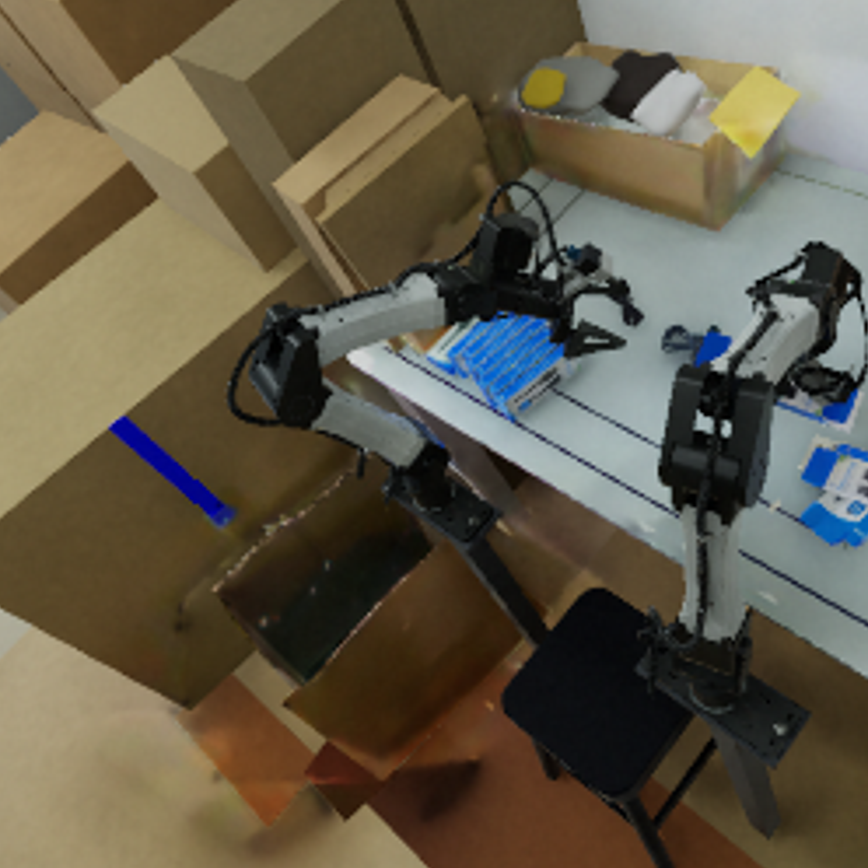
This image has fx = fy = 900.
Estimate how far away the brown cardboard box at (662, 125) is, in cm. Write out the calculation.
True span: about 49.6 cm
Edge pixels: (518, 86), (783, 159)
Span in pixels = sqrt((783 - 518)^2 + (159 - 86)^2) = 275 px
Distance from the camera = focal length * true span / span in pixels = 900 * 49.6 / 275 = 162.3 cm
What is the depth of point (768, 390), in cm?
81.6
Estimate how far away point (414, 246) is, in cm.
147.5
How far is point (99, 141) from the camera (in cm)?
240.0
